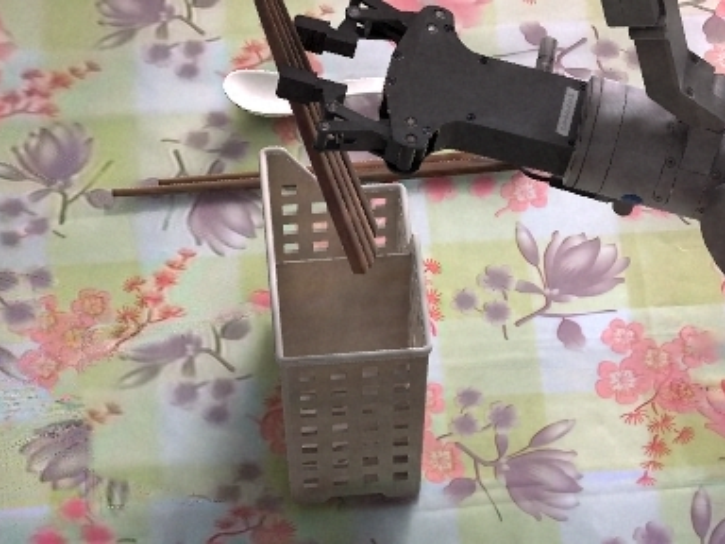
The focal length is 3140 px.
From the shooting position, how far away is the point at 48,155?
199.9 cm

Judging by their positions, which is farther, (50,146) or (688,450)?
(50,146)

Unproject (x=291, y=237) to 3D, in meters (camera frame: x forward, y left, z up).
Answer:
(1.869, 0.042, 0.021)

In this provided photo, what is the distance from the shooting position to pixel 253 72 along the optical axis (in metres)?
2.02

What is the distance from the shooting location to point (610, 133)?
1.54 m

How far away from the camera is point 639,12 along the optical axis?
1459mm

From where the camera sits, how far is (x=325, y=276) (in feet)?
5.86

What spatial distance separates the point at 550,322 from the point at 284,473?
19.5cm

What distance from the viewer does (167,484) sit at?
185.1 cm

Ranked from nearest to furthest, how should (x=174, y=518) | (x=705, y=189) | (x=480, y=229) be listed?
1. (x=705, y=189)
2. (x=174, y=518)
3. (x=480, y=229)

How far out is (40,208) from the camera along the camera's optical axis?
1974 millimetres

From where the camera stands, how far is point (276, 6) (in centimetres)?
153.0

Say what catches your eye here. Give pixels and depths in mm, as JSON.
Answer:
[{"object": "brown chopstick", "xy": [323, 182], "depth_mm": 1629}, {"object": "cream utensil holder", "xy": [380, 320], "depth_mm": 1823}]

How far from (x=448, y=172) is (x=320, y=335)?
0.20 metres

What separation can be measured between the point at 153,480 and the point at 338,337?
14.0cm

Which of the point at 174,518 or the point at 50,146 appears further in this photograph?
the point at 50,146

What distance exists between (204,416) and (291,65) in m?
0.38

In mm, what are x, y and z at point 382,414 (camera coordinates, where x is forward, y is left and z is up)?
(1770, -11, -80)
